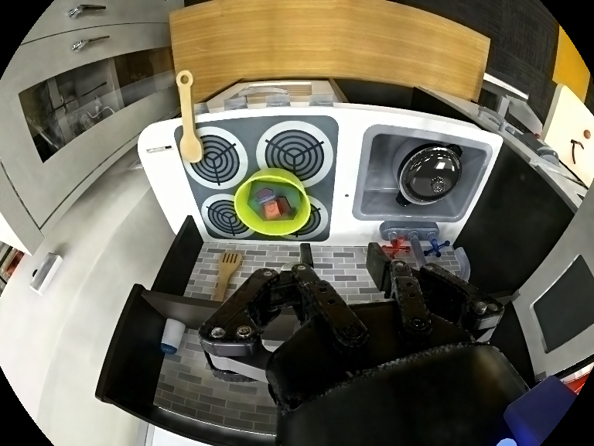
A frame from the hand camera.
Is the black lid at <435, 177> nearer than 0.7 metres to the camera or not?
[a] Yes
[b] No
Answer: [a] Yes
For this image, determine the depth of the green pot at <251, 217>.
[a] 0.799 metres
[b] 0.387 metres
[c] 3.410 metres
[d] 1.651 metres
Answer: [b] 0.387 metres
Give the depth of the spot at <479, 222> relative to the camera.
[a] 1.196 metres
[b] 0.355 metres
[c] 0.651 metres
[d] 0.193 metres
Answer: [b] 0.355 metres
